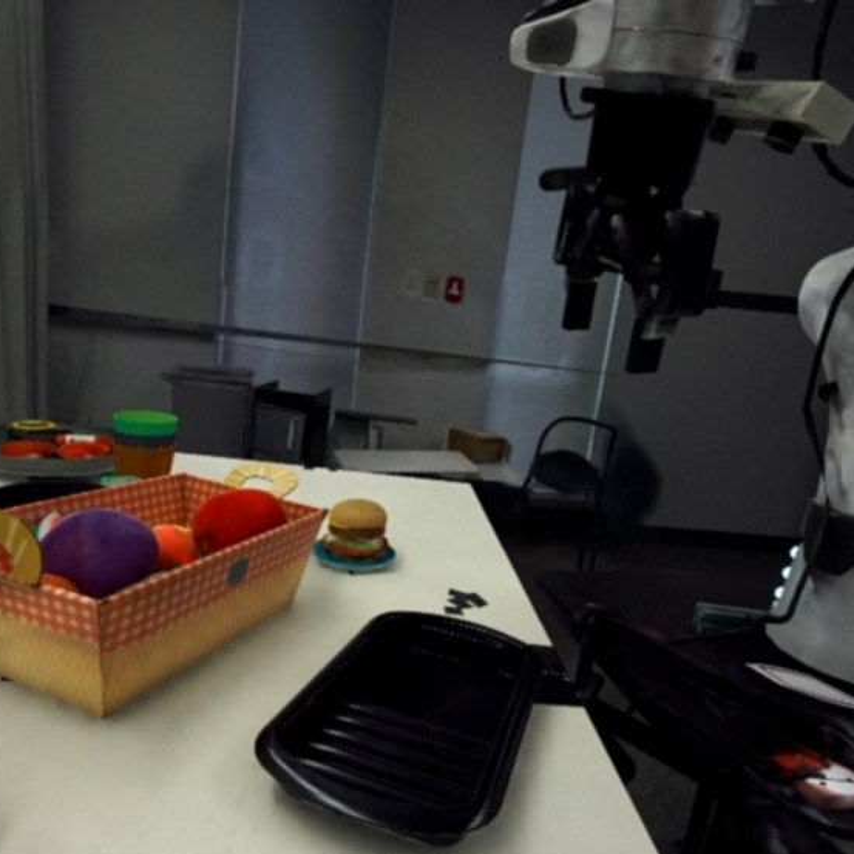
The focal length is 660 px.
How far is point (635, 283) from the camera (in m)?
0.410
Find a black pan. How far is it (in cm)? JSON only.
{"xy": [436, 706], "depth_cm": 50.5}
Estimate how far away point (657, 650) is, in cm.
62.5
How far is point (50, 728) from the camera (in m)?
0.428
